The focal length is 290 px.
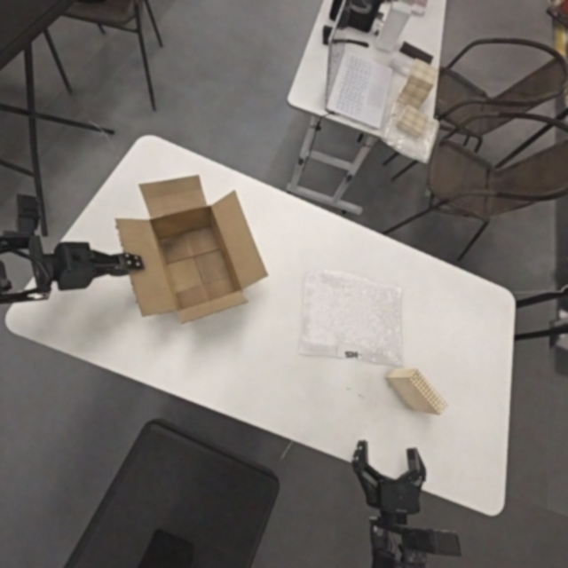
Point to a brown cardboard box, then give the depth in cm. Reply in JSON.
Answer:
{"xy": [202, 255], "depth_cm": 73.3}

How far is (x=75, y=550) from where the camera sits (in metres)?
0.94

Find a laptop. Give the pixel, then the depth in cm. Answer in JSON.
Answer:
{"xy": [353, 87], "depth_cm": 117.5}

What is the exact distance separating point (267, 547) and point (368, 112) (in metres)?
1.83

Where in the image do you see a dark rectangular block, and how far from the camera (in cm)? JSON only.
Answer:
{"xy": [414, 55], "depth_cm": 130.7}

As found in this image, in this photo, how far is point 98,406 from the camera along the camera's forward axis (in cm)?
127.6

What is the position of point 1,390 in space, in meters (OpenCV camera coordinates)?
(-1.190, 0.450, 1.230)

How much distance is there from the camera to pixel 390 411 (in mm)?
703

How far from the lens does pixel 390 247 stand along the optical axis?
2.808 ft

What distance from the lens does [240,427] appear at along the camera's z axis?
1350mm

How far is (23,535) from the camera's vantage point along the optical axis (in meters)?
1.10

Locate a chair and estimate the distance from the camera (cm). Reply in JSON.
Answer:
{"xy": [542, 181], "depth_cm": 138.4}

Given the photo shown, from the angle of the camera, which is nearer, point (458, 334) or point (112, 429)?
point (458, 334)

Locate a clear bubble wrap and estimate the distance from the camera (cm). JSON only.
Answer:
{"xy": [332, 318], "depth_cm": 74.6}

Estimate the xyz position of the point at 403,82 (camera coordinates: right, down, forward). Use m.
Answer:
(0.515, -0.872, 1.262)

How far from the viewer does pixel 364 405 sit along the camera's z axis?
69.5 cm

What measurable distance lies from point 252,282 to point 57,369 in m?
1.22

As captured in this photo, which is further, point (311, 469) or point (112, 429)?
point (311, 469)

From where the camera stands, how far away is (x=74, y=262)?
0.46m

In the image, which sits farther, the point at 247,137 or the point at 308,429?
the point at 247,137

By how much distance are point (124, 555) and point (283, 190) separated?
176.3cm

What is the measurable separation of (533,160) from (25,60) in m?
2.27
